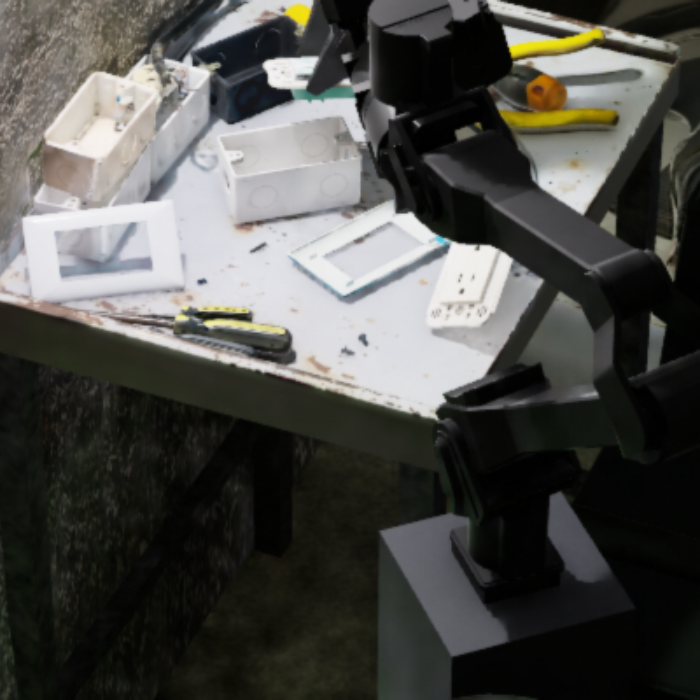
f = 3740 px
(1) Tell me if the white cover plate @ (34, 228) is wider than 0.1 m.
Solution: No
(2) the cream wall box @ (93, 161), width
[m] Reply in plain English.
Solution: Just about 0.07 m.
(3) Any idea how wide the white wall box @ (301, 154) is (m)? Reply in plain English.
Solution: 0.08 m wide.
